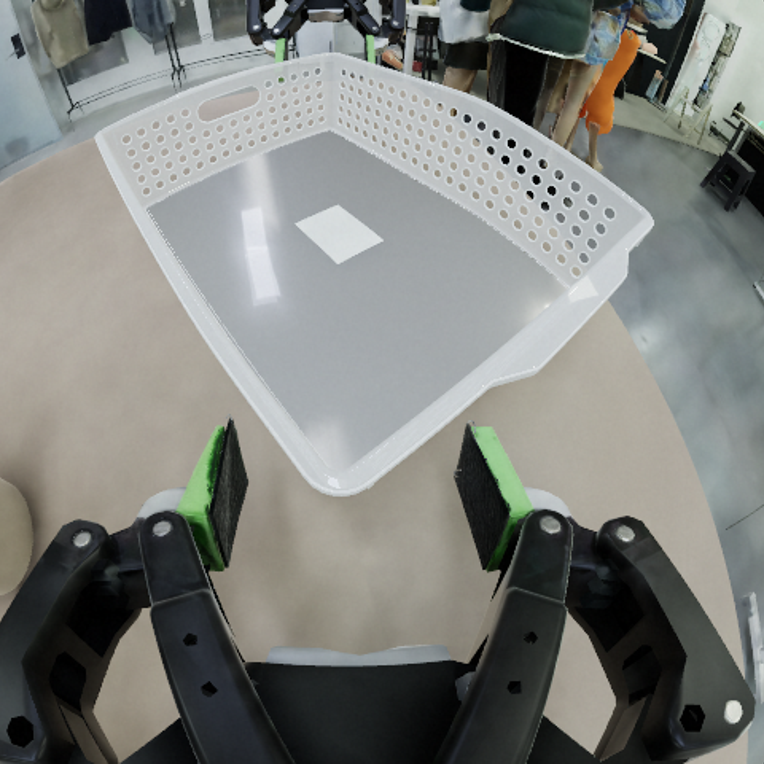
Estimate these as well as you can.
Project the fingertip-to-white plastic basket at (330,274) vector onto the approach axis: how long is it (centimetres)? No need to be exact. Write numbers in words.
Twelve centimetres
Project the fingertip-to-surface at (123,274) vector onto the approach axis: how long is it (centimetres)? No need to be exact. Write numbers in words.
Fourteen centimetres
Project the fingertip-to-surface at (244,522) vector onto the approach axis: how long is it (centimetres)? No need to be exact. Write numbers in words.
One centimetre
